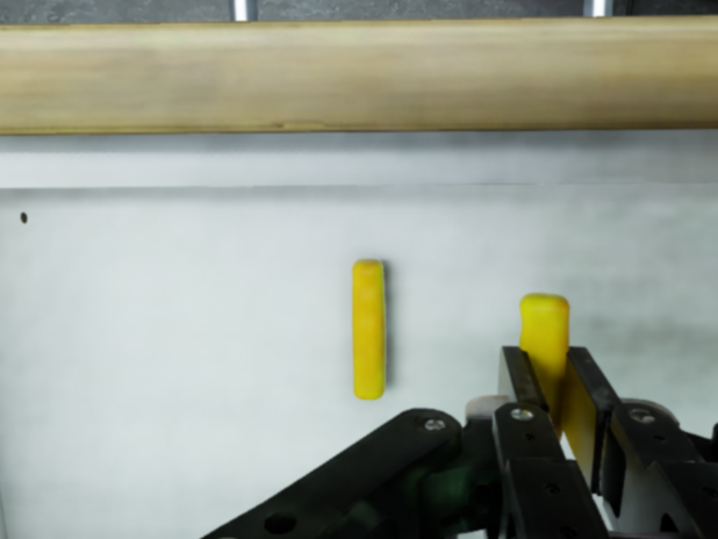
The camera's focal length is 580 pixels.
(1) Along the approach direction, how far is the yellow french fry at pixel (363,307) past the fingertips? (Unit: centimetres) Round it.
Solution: 5
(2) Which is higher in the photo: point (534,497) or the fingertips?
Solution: the fingertips
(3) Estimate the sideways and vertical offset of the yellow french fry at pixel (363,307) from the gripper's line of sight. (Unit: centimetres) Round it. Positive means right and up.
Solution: -6, +0
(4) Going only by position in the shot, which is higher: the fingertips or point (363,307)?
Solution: point (363,307)
